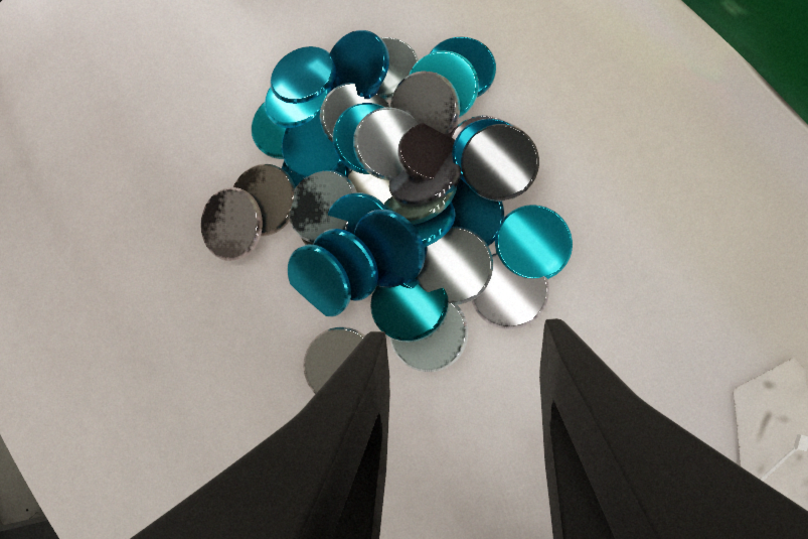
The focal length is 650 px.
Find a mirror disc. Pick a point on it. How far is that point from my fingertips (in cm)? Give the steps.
Where the fingertips would meet: at (464, 354), depth ≈ 11.4 cm
Mirror disc: at (529, 254), depth ≈ 22.3 cm
Forward = object depth - fingertip depth = 22.3 - 11.4 = 10.9 cm
Right of the fingertips ≈ 2.7 cm
Down from the fingertips ≈ -0.7 cm
Total distance = √(forward² + right² + down²) = √(10.9² + 2.7² + (-0.7)²) = 11.3 cm
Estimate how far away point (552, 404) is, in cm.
10.0
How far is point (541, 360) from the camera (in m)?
0.113
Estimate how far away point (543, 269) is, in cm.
22.2
